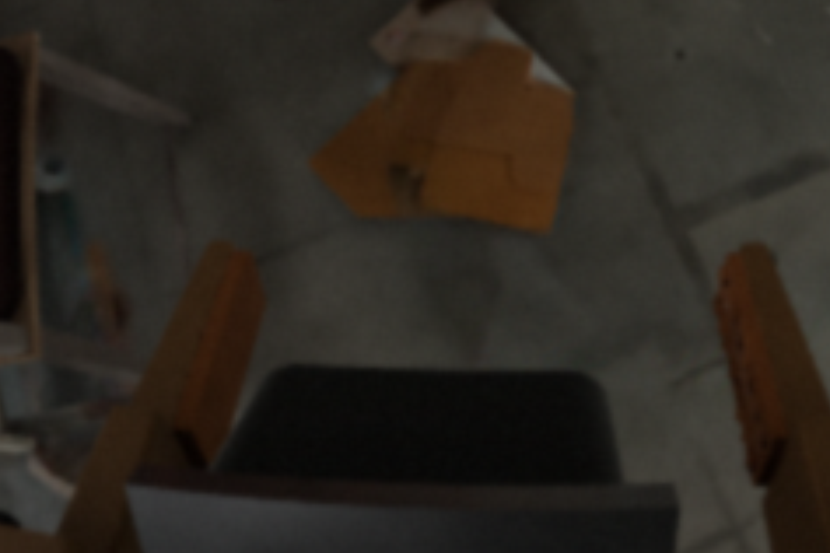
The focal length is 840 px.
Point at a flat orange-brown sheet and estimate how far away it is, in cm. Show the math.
Location: (467, 120)
Opposite edges: (350, 121), (567, 138)
Apparent span = √((567 - 350)² + (138 - 121)²) = 218 px
Physical span ≈ 30.0 cm
Distance = focal length · physical span / apparent span = 840 · 30.0 / 218 = 115.6 cm
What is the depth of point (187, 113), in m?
1.149
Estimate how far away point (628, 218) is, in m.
1.108
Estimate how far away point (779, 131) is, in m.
1.161
